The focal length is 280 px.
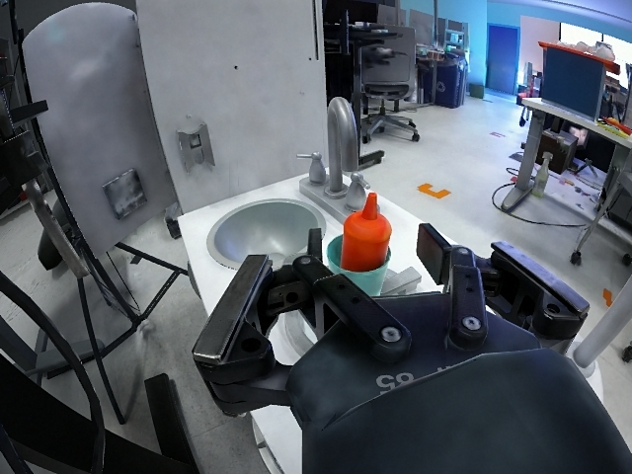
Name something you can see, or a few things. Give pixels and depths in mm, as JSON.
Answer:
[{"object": "blue box", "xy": [566, 90], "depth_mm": 737}, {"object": "tap spout", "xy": [336, 130], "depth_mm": 355}, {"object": "faucet handle", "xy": [318, 179], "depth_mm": 438}]

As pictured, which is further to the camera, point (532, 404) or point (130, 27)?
point (130, 27)

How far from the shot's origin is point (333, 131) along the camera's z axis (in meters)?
0.355

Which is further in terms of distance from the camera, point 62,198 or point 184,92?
point 62,198

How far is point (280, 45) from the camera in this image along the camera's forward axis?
37.0 cm

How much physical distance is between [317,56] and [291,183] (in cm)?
23.1

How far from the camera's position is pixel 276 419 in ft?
0.592

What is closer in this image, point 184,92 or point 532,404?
point 532,404

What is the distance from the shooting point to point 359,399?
60mm

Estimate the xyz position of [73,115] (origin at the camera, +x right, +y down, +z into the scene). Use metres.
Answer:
(-0.453, -0.228, 0.352)

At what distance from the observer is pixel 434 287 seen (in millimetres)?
277

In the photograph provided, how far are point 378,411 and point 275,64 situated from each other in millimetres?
462

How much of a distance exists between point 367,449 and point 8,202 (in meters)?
0.334

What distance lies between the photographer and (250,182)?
1.547ft

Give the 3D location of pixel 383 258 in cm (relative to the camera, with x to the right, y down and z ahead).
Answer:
(4.9, 1.5, 20.0)

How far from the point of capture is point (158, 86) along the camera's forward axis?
12.23 inches

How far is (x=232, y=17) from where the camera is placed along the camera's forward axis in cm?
30.8

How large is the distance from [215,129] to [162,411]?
2.096 ft
